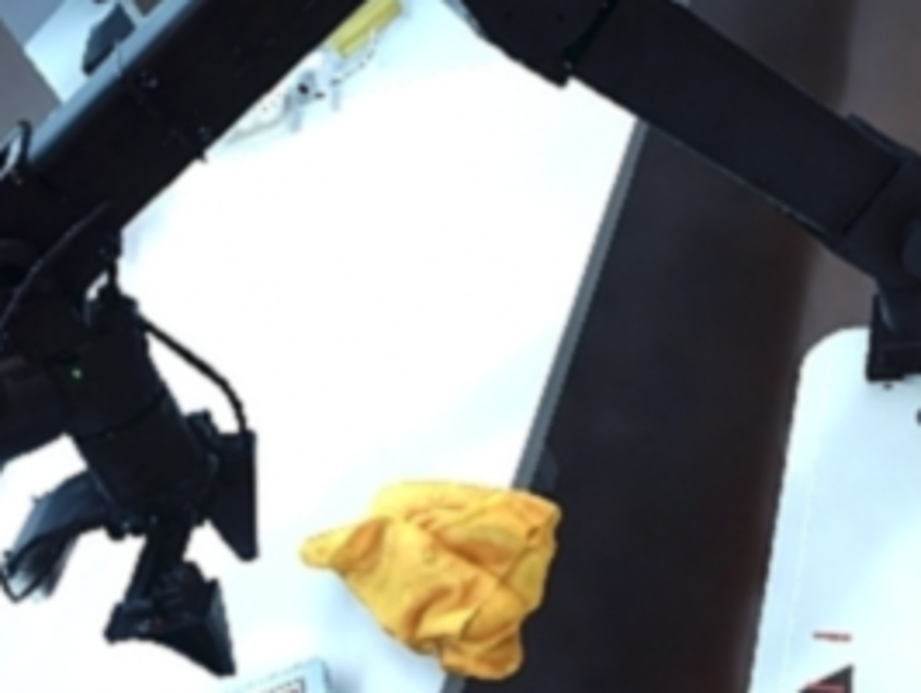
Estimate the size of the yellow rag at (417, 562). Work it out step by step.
Physical size ≈ 15.1 cm
Endpoints: (315, 533), (539, 597)
Size in pixels = √((539 - 315)² + (597 - 533)²) = 233 px
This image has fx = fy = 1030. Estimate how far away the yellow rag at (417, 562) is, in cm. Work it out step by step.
Depth = focal length · physical size / size in pixels = 1030 · 15.1 / 233 = 66.8 cm
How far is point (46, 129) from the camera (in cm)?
44.7
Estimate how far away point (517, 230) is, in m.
0.896
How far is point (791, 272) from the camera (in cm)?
177.0
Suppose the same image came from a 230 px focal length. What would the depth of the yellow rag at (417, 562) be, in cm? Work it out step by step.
Depth = focal length · physical size / size in pixels = 230 · 15.1 / 233 = 14.9 cm
